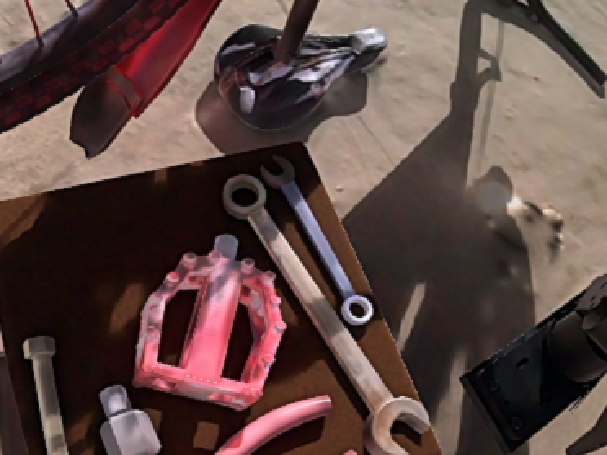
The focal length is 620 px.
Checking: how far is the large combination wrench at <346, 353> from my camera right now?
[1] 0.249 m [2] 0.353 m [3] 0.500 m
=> [2]
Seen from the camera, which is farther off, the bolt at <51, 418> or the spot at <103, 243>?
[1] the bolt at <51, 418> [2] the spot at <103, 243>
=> [2]
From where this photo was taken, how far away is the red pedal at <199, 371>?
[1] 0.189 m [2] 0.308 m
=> [2]
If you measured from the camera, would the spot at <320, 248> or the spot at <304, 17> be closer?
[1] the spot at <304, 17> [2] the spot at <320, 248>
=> [2]
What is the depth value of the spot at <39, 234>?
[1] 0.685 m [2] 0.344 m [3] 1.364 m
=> [2]
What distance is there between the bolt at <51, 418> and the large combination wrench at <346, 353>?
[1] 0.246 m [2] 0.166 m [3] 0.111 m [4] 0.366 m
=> [2]
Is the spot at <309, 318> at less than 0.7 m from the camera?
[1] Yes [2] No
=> [1]
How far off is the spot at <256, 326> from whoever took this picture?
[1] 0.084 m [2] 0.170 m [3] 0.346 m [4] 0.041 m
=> [3]
